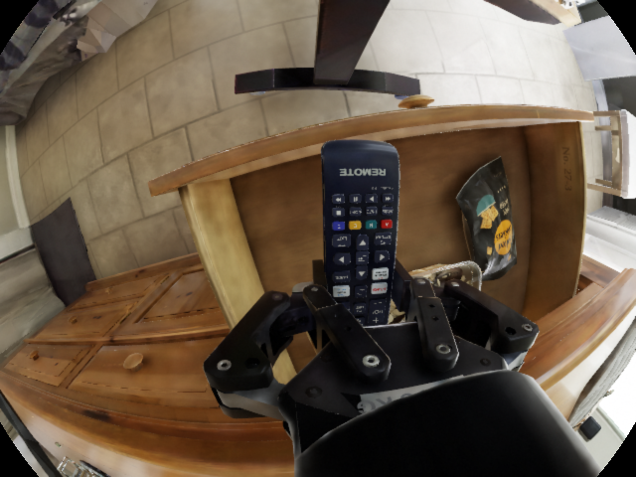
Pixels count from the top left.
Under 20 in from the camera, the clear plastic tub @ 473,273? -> yes
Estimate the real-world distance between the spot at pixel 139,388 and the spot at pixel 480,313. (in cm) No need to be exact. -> 43 cm
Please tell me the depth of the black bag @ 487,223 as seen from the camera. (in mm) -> 289 mm
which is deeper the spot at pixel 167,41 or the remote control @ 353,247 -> the spot at pixel 167,41
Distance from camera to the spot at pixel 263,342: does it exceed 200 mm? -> no
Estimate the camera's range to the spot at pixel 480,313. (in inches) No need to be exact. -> 4 in
